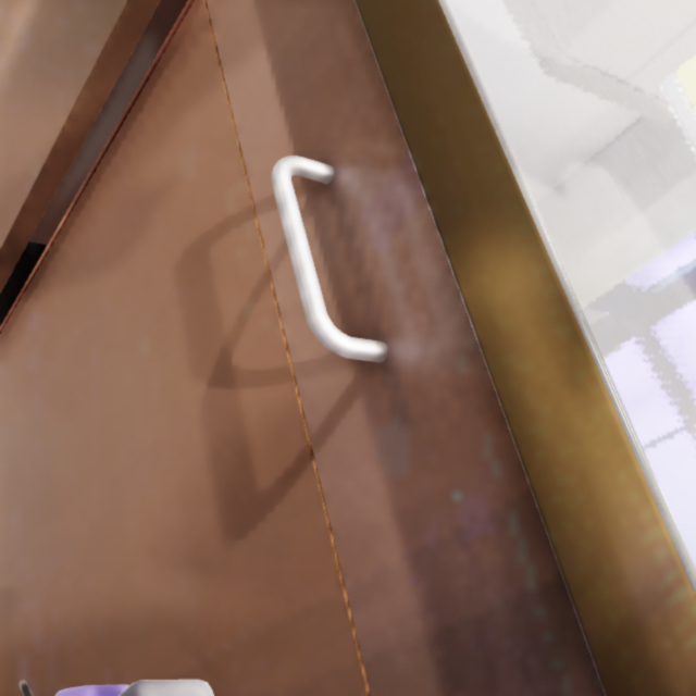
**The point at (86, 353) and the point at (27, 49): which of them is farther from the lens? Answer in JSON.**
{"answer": "point at (27, 49)"}

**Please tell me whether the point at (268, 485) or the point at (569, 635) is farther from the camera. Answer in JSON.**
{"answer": "point at (268, 485)"}

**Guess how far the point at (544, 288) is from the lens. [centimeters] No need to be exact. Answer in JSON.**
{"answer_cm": 24}

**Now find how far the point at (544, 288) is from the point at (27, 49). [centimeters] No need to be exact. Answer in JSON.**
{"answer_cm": 61}

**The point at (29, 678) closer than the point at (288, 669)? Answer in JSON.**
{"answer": false}

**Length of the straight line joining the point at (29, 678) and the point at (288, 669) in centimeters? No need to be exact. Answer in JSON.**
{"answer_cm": 36}

